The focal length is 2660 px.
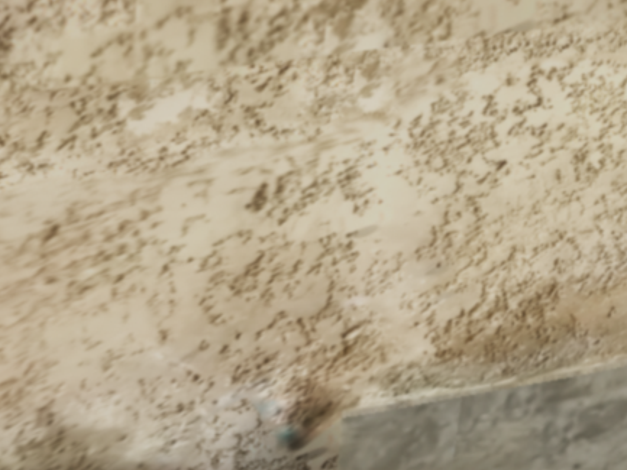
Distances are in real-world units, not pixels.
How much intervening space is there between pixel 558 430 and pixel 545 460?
0.06 metres

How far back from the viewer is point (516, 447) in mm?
3345

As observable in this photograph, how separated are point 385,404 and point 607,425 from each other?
0.32m

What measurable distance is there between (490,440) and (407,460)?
0.11m

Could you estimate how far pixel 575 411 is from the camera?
332.8 cm

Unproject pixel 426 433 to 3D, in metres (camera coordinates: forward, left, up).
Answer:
(3.281, -0.140, -0.245)

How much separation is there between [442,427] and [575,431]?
0.19 m

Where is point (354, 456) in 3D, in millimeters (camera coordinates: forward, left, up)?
(3274, -50, -273)

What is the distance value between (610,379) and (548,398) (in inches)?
3.22

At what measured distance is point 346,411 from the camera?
321.6cm

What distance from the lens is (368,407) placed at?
3221 millimetres

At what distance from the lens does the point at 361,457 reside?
327.9 cm

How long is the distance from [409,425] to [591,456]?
0.28 meters

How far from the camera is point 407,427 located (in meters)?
3.27

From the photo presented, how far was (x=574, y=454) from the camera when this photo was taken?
338.6cm

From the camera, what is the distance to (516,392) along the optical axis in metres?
3.27

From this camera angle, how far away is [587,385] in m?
3.30

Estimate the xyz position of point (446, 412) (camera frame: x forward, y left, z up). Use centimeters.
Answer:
(326.6, -16.4, -21.9)
